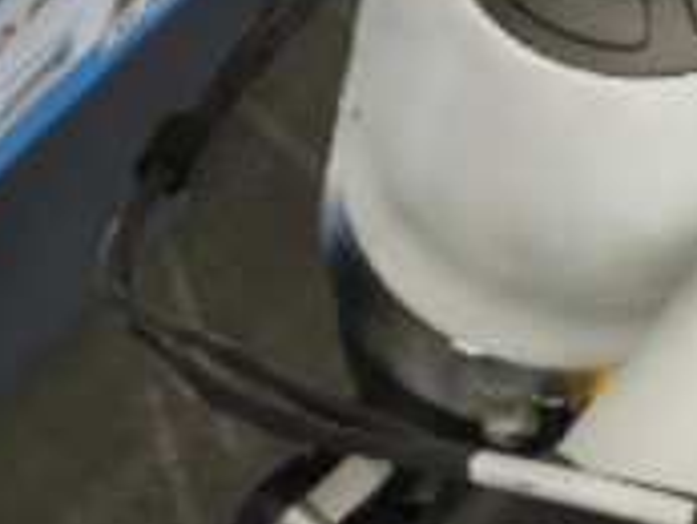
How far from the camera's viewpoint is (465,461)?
2.363 feet

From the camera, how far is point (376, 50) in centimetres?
76.1

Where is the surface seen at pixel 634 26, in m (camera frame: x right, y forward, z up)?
(0.048, 0.708, 0.039)

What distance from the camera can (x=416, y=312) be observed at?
82.7 centimetres

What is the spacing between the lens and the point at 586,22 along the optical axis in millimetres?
709

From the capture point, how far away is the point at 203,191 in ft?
7.271

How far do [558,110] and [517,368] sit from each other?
125 mm

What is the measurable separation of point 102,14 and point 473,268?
890mm

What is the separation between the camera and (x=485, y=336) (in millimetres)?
820

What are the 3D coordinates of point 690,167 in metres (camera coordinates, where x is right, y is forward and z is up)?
(0.059, 0.732, 0.016)

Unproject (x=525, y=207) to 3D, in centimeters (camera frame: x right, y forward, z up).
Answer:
(3.1, 75.2, 1.0)

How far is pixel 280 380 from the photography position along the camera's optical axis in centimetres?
76.6

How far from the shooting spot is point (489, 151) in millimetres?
741

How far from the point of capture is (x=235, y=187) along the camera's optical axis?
2.220 meters
